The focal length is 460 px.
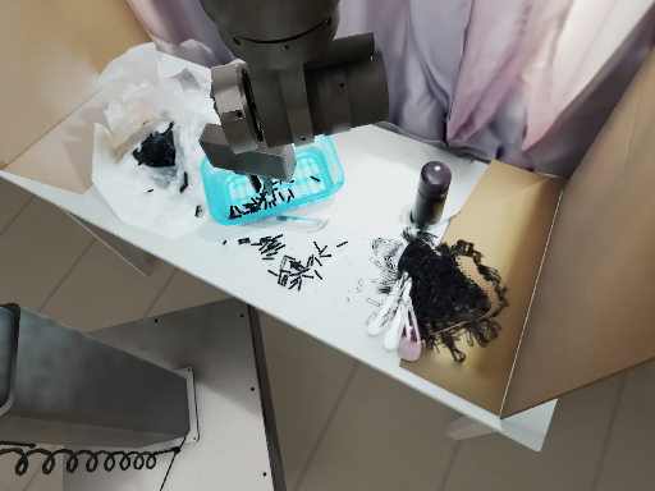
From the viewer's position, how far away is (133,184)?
3.514 ft

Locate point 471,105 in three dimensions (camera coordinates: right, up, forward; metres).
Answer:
(0.270, 0.263, 0.860)

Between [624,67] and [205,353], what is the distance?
1.108 meters

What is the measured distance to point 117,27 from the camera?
1.170 metres

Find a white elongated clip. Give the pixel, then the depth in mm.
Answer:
(394, 333), 868 mm

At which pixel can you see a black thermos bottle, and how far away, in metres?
(425, 207), 0.893 metres

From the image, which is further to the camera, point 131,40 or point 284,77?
point 131,40

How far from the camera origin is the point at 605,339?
0.458 m

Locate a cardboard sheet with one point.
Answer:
[614, 335]

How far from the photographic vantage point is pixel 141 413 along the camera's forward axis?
90.8 centimetres

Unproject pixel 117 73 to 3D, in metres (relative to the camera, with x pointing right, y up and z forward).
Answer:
(-0.566, 0.462, 1.232)

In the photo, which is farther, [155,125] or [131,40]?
[131,40]

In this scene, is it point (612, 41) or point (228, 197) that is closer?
point (612, 41)

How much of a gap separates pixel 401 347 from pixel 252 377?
1.642 ft

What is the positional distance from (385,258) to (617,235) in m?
0.461

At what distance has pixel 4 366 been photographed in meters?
0.590

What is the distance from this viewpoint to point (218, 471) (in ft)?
3.637

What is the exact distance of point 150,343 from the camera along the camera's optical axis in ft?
4.131

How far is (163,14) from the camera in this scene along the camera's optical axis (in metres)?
1.189

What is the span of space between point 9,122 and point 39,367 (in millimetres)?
737
